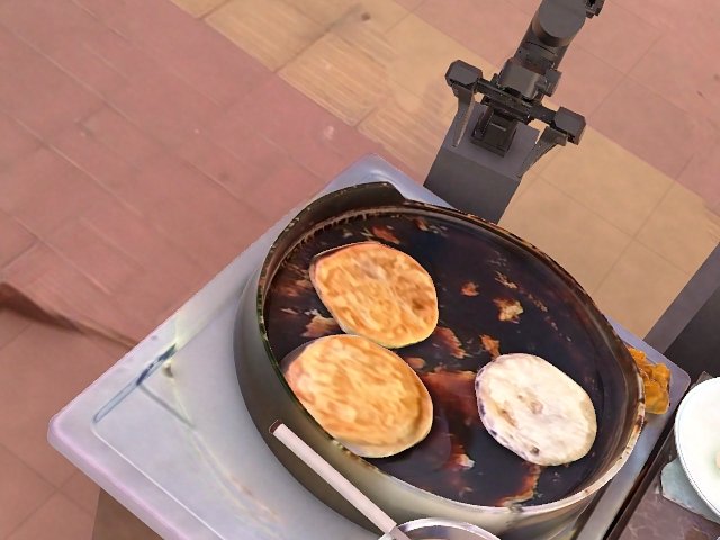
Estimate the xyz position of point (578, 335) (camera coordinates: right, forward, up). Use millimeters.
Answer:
(318, 1726, -96)

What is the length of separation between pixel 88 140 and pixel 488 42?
1.206 m

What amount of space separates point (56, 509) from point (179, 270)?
607mm

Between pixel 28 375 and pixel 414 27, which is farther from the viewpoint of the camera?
pixel 414 27

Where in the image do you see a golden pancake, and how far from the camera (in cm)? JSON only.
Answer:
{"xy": [365, 296], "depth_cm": 162.2}

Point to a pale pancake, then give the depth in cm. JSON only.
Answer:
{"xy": [527, 395], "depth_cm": 160.3}

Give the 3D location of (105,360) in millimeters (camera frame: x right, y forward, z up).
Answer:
(-506, 2356, -180)

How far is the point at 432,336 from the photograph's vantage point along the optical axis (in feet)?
5.360

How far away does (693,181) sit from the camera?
3152 mm

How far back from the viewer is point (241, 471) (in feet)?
4.773

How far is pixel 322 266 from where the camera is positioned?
1.632 metres

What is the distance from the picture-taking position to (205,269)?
2554 millimetres

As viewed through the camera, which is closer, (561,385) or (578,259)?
(561,385)

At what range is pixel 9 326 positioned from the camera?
2345 millimetres

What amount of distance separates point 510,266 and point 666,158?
1561mm

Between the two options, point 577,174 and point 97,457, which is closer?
point 97,457

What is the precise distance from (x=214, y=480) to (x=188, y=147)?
4.714ft

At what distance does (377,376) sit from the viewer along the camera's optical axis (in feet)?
5.027

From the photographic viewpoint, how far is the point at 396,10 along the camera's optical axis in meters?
3.286
